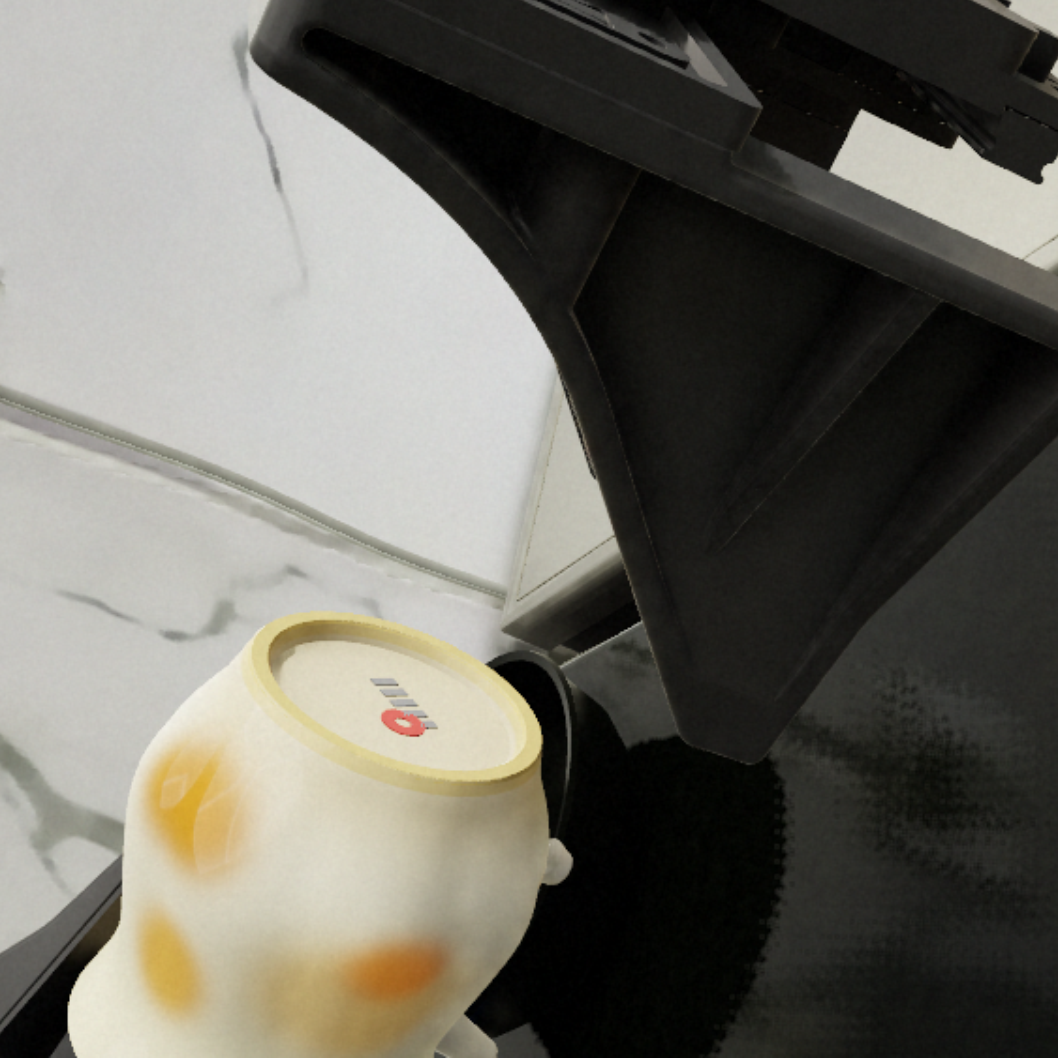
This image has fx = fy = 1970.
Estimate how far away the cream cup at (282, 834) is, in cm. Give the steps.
Physical size ≈ 6.3 cm
Opposite edges: (124, 834), (548, 834)
Apparent size = 548 - 124 = 424 px
Distance = focal length × physical size / apparent size = 1970 × 6.3 / 424 = 29.3 cm
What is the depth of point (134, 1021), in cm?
29.9
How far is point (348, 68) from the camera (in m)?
0.195
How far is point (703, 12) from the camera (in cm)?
25.8
